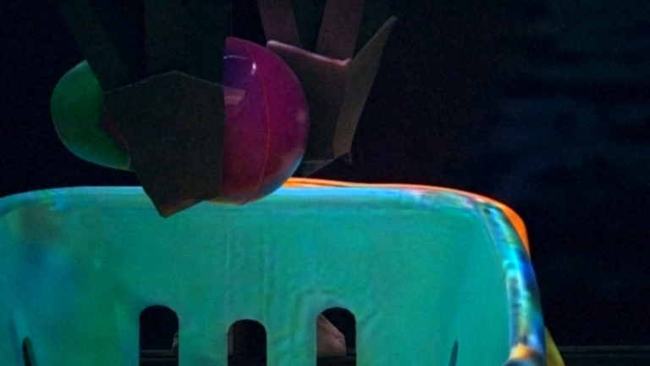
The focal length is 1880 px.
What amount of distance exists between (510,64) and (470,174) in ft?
0.17

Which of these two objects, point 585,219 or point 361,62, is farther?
point 585,219

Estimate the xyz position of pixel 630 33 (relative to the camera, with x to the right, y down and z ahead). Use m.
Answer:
(0.136, -0.067, 0.840)

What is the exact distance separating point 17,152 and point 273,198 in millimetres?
210

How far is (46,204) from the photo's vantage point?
2.169 feet

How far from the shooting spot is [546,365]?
1.583 feet

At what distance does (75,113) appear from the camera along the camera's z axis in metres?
0.45

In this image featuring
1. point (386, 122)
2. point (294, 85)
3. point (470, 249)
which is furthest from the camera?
point (386, 122)

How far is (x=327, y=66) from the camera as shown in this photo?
43.2 centimetres

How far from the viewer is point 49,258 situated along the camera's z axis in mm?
661

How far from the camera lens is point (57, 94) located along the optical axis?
1.495 ft

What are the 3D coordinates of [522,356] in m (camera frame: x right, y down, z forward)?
(0.050, 0.044, 0.476)

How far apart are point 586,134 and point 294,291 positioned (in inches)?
8.91

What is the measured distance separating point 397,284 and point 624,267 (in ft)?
0.73

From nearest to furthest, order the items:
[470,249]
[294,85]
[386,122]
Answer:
[294,85], [470,249], [386,122]

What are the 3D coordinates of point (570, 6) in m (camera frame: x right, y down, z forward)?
(0.109, -0.078, 0.836)

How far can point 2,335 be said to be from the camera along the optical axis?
0.61 metres

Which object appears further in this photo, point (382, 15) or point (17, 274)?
point (17, 274)

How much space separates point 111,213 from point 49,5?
0.19 m

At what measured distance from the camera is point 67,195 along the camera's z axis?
66.6cm

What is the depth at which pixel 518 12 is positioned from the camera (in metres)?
0.84

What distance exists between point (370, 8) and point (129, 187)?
0.26m
